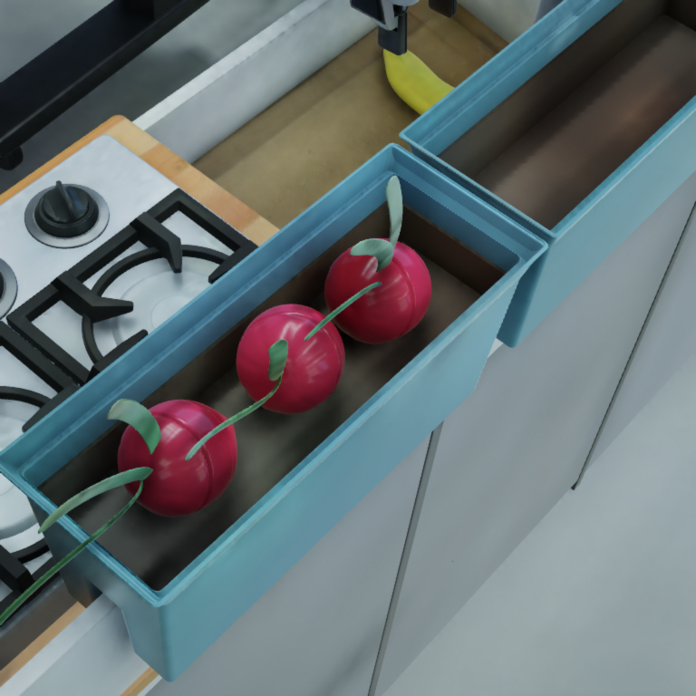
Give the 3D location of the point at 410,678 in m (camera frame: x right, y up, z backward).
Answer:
(0.059, -0.309, -1.329)

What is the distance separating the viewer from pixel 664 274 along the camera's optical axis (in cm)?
116.9

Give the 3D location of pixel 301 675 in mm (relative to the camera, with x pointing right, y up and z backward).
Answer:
(-33, -230, -999)

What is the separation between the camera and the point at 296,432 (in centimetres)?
66.3

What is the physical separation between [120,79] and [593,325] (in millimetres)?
879

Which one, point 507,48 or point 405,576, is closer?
point 507,48

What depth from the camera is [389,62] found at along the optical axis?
1081mm

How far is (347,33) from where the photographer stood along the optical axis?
1088 mm

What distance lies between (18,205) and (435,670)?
674mm

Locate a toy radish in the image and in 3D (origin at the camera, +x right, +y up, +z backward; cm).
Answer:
(178, 487), at (-7.2, -5.9, -59.8)

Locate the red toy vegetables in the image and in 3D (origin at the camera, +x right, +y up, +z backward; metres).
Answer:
(383, 288), at (0.017, 0.028, -0.660)

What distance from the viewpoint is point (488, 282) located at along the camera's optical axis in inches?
27.98

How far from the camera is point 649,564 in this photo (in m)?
1.420

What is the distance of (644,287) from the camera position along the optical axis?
3.734ft

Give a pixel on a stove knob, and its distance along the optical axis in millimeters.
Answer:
(63, 219), 845 millimeters

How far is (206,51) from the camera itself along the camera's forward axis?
1.789m

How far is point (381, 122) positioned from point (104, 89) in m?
0.753

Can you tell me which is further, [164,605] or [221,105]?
[221,105]

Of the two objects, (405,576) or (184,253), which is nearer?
(184,253)

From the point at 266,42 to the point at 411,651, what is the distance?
57.5cm
